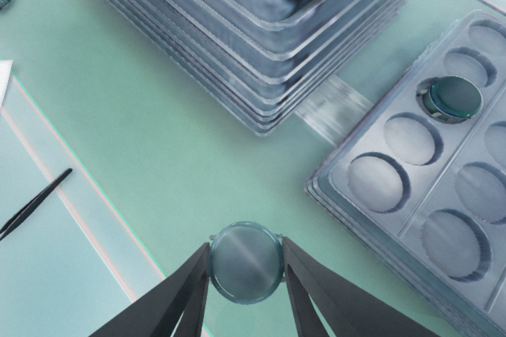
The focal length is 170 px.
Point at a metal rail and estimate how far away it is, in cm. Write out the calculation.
Location: (335, 119)
Endpoints: (314, 130), (352, 88)
Size in pixels = √((352 - 314)² + (130 - 88)²) = 57 px
True size ≈ 7.2 cm
Distance = focal length × true size / size in pixels = 170 × 7.2 / 57 = 21.5 cm
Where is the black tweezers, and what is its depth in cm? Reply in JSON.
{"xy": [27, 208], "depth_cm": 20.1}
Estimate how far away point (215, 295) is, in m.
0.184
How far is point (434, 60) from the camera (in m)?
0.174
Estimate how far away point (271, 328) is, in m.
0.176
